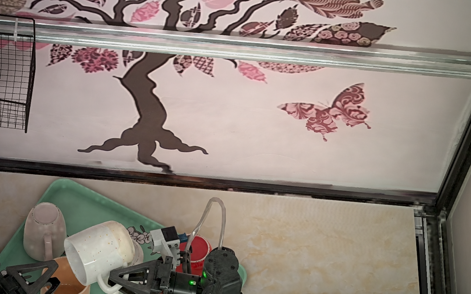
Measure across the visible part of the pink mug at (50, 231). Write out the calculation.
True span ≈ 7.8 cm
Edge pixels: (24, 230), (66, 232)
Span in pixels = sqrt((66 - 24)^2 + (232 - 230)^2) = 42 px
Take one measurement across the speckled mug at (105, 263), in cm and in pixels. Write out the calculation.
True span ≈ 11.8 cm
Edge pixels: (89, 227), (117, 290)
Span in pixels = sqrt((117 - 89)^2 + (290 - 227)^2) = 69 px
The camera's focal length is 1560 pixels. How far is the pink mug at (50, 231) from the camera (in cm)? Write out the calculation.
Depth = focal length * true span / span in pixels = 1560 * 7.8 / 42 = 289.7 cm
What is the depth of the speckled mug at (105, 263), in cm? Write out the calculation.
Depth = focal length * true span / span in pixels = 1560 * 11.8 / 69 = 266.8 cm
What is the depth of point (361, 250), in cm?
304.8
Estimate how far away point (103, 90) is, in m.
2.942
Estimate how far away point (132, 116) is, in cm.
300.6
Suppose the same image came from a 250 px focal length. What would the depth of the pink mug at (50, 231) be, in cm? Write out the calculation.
Depth = focal length * true span / span in pixels = 250 * 7.8 / 42 = 46.4 cm
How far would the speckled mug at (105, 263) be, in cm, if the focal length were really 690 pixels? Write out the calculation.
Depth = focal length * true span / span in pixels = 690 * 11.8 / 69 = 118.0 cm
